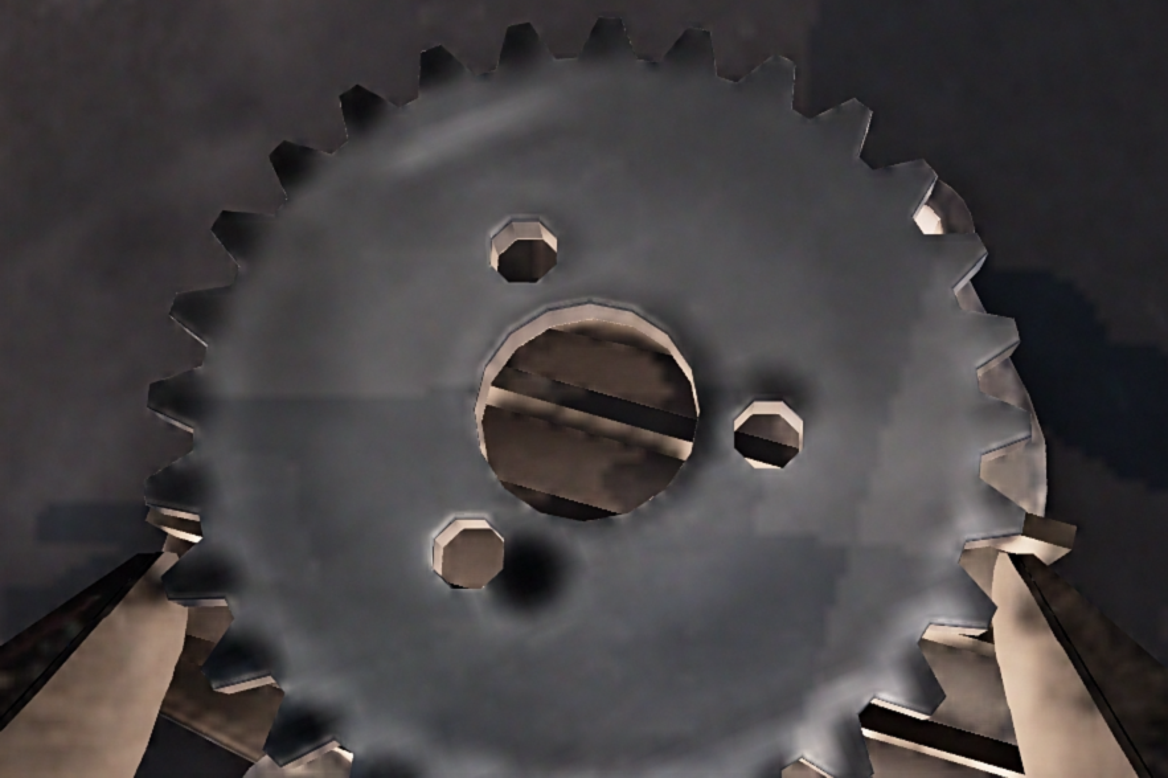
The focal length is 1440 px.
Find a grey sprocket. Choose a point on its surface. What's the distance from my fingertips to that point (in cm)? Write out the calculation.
Where the fingertips would meet: at (590, 567), depth ≈ 10.6 cm
Grey sprocket: at (360, 252), depth ≈ 10.6 cm
Forward = object depth - fingertip depth = 10.6 - 10.6 = 0.0 cm
Right of the fingertips ≈ -1.7 cm
Down from the fingertips ≈ -2.3 cm
Distance = √(forward² + right² + down²) = √(0.0² + (-1.7)² + (-2.3)²) = 2.9 cm
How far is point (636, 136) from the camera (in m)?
0.108
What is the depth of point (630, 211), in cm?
10.6
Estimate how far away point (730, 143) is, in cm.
10.8
